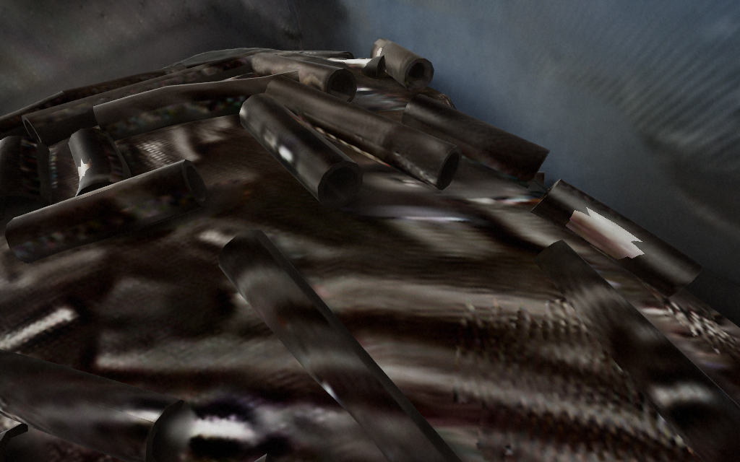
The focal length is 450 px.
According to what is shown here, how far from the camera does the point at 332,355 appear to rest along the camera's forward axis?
10.1 centimetres

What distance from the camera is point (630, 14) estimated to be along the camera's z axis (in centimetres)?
15.5

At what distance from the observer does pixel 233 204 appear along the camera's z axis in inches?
5.38

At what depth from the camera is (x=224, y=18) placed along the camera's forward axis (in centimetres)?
31.2

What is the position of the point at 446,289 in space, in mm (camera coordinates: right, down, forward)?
(20, 16, 120)

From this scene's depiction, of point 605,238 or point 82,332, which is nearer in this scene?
point 82,332

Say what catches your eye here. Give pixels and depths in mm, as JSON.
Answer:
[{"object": "pipe", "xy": [45, 227], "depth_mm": 129}, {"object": "heaped tube", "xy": [631, 337], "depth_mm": 116}]

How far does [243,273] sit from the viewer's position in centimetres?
11.4

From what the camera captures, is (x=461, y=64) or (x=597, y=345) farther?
(x=461, y=64)

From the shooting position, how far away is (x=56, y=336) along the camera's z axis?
120mm

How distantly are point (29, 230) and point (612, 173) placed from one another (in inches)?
8.04

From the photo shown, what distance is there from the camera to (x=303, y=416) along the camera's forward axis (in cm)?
9.7

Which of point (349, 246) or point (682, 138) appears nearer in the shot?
point (349, 246)

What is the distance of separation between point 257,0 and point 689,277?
1.017ft

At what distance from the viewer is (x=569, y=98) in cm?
18.7

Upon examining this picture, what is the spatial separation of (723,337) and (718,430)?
1.50 inches

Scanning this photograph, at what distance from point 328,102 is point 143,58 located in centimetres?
19.8

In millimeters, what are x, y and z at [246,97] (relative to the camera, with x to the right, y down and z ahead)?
(-47, -51, 174)
